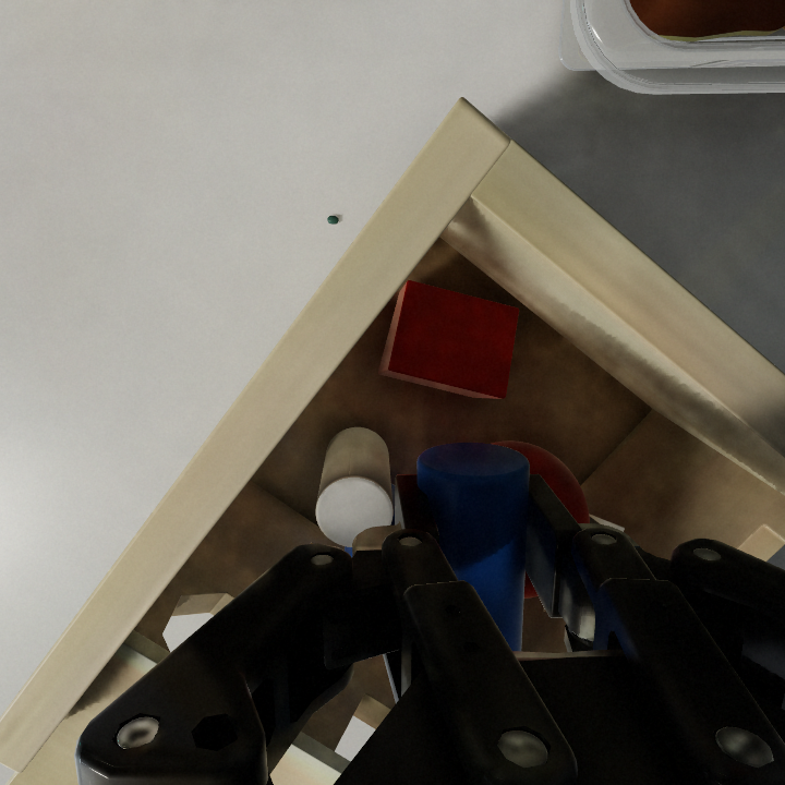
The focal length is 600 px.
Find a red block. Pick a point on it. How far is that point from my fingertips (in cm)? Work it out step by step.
Where the fingertips would meet: pixel (465, 508), depth ≈ 17.1 cm
Red block: pixel (468, 359), depth ≈ 19.3 cm
Forward = object depth - fingertip depth = 19.3 - 17.1 = 2.2 cm
Right of the fingertips ≈ 0.5 cm
Down from the fingertips ≈ -4.4 cm
Distance = √(forward² + right² + down²) = √(2.2² + 0.5² + (-4.4)²) = 4.9 cm
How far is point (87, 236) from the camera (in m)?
0.22
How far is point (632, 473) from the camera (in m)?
0.22
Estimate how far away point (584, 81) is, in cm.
20.8
